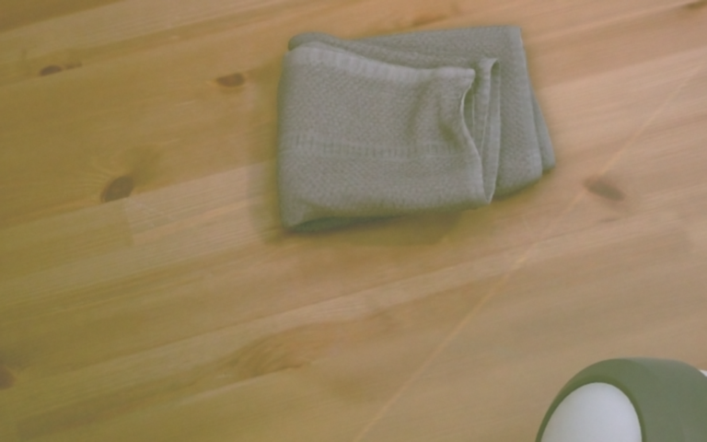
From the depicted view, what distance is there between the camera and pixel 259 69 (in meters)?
1.291

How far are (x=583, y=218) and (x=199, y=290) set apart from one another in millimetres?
322

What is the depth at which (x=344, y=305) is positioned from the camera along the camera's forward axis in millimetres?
1185

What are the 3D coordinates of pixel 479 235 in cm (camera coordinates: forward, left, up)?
(121.1, -10.4, -1.2)

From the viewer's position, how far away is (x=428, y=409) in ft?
3.747

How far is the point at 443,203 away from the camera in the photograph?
115.5cm

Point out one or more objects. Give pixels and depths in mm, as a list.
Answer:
- gray towel (358, 161): 1191 mm

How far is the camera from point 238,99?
1.278 metres

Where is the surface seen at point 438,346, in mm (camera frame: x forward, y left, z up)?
(1166, -68, -100)

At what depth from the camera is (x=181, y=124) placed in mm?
1267

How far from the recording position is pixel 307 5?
52.05 inches

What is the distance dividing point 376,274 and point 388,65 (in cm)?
18.2

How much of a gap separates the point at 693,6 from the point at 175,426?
590mm

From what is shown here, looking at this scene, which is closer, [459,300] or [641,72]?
[459,300]

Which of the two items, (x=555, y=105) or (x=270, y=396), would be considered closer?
(x=270, y=396)

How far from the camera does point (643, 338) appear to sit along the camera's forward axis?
3.821 feet

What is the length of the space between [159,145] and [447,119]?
251mm

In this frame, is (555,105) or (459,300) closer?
(459,300)
